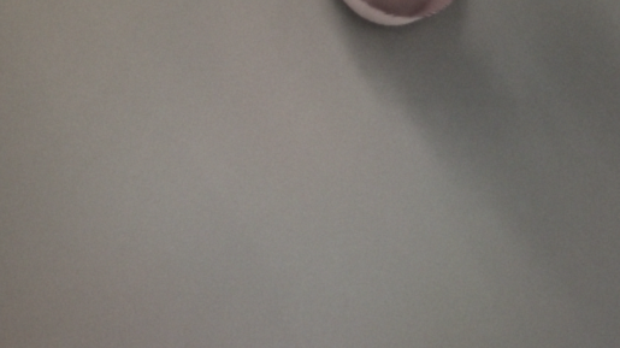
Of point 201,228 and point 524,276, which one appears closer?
point 201,228

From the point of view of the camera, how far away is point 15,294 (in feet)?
1.25

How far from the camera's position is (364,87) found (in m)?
0.44

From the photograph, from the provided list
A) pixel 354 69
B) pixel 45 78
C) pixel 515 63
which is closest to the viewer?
pixel 45 78

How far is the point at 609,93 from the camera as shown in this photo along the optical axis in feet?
1.61

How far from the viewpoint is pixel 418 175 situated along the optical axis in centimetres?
44.6

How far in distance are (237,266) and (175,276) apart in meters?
0.05

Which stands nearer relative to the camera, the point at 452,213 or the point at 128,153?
the point at 128,153

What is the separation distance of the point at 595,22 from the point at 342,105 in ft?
0.92

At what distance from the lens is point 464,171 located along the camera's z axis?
455mm

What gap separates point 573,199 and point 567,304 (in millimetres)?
95

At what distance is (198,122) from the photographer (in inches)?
16.32

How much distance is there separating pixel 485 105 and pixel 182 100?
26.9 cm

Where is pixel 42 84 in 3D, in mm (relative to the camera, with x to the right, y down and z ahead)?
(-203, -68, 395)

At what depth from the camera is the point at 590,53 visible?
0.49 metres

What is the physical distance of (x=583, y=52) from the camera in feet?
1.61

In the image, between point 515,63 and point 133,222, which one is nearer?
point 133,222

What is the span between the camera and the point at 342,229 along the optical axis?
1.407ft

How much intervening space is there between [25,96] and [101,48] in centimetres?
6.6

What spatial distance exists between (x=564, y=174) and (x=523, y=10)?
0.16 meters

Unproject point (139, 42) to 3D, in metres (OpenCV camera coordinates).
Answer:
(-0.137, -0.105, 0.411)

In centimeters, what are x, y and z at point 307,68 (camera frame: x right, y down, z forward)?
(-0.2, -9.1, 43.6)

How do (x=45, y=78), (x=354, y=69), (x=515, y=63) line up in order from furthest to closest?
(x=515, y=63), (x=354, y=69), (x=45, y=78)
